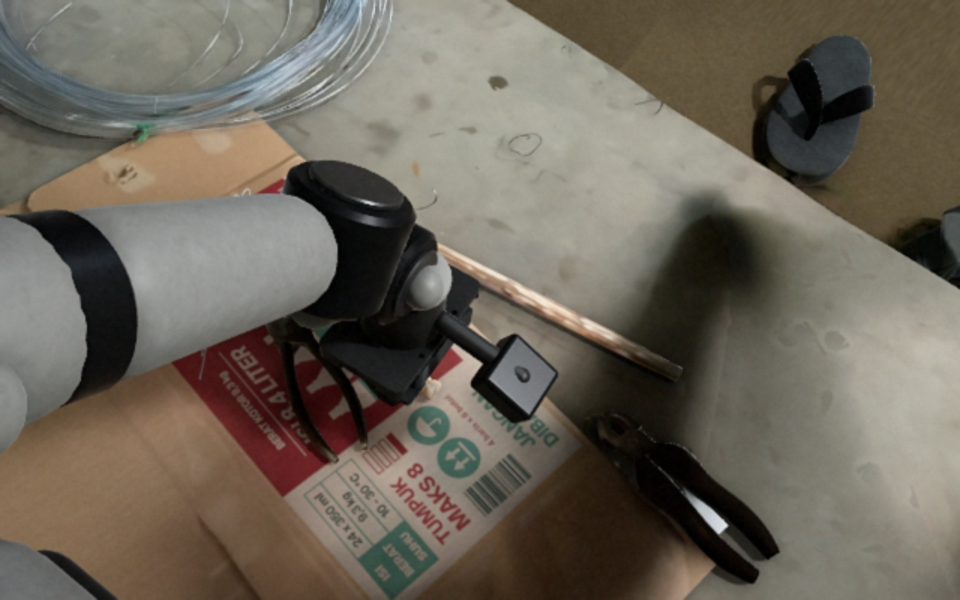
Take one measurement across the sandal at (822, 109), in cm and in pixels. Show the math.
True span ≈ 10.1 cm
Edges: (783, 91), (859, 127)
Apparent span = √((859 − 783)² + (127 − 91)²) = 84 px
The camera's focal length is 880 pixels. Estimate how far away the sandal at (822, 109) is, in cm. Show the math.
Depth = focal length × true span / apparent span = 880 × 10.1 / 84 = 105.8 cm
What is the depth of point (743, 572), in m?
0.611
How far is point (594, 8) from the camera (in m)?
1.194
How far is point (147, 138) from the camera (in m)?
0.789
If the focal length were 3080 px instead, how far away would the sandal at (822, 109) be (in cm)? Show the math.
Depth = focal length × true span / apparent span = 3080 × 10.1 / 84 = 370.3 cm
